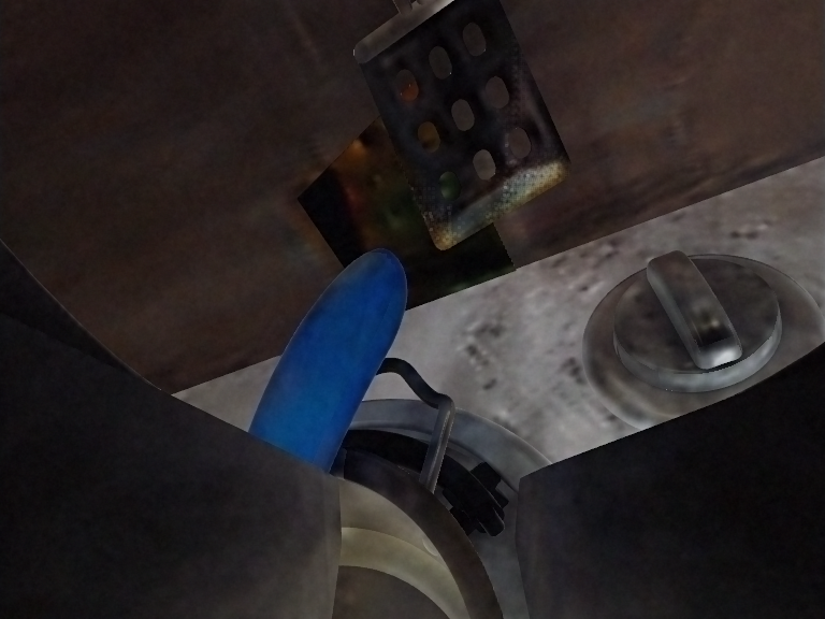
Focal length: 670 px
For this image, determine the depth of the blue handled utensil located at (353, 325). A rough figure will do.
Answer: about 12 cm
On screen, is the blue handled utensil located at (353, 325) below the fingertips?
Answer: no
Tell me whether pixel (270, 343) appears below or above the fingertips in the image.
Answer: above
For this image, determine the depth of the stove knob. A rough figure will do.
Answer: about 14 cm
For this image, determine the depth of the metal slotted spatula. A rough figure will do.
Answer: about 11 cm
